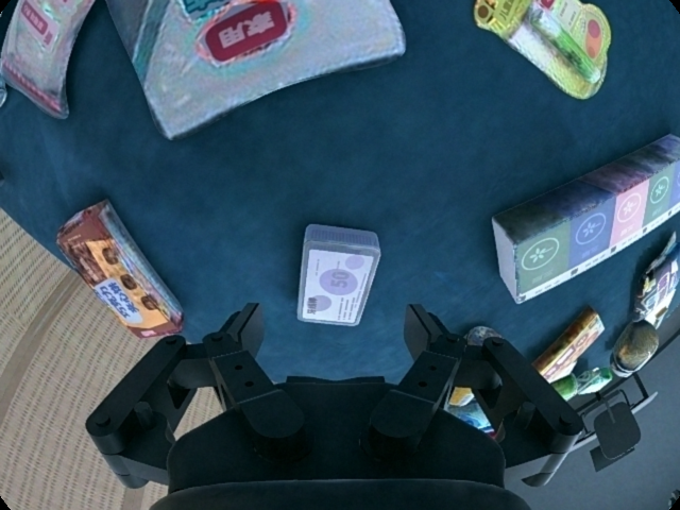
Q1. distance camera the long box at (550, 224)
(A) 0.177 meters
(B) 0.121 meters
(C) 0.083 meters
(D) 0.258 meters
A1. (A) 0.177 meters

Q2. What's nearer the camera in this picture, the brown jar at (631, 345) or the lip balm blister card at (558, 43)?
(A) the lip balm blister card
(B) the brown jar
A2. (A) the lip balm blister card

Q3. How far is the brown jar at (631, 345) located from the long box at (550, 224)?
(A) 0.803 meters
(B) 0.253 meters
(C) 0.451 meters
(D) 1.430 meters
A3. (C) 0.451 meters

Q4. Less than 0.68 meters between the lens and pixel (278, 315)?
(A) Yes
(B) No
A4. (A) Yes

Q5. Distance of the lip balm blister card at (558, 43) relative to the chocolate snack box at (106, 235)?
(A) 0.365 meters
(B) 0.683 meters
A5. (A) 0.365 meters

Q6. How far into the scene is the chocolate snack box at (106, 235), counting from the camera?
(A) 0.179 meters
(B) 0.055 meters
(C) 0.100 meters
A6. (A) 0.179 meters

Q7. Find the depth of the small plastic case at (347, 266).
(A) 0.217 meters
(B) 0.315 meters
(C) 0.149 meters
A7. (A) 0.217 meters

